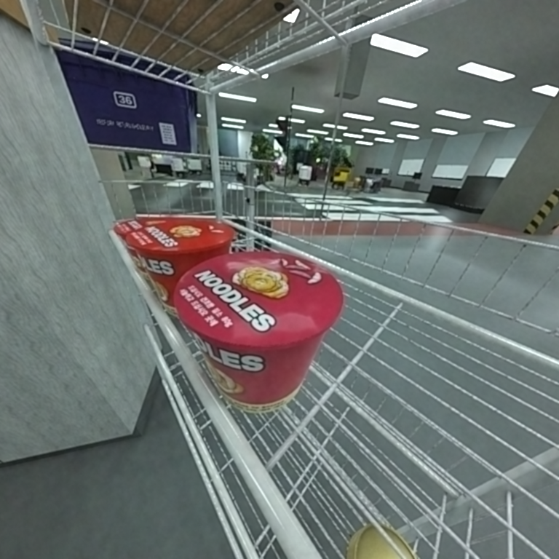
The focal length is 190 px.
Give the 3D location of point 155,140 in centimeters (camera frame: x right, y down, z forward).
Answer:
(-60.0, -67.4, 90.8)

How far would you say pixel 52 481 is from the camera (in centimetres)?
48.1

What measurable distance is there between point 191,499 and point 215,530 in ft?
0.290

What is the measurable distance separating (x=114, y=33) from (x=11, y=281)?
355mm

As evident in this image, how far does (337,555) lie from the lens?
0.419 metres

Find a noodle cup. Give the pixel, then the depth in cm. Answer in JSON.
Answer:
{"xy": [284, 311], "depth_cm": 9.1}

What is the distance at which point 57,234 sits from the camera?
0.331 m

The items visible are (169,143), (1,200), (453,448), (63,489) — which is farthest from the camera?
(169,143)

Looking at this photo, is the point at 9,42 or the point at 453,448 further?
the point at 453,448

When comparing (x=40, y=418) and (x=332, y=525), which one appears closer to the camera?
(x=40, y=418)

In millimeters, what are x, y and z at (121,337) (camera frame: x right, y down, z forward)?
(-418, 153, 498)

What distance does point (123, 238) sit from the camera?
0.711 ft

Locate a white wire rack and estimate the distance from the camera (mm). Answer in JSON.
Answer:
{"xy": [494, 490], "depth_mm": 227}

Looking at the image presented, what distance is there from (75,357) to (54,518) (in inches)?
17.14

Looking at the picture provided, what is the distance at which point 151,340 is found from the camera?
46.9cm

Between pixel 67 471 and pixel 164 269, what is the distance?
774mm

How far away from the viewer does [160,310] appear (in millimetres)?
190

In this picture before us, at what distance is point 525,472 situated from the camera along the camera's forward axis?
7.97 inches

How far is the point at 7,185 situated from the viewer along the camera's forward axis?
10.23 inches
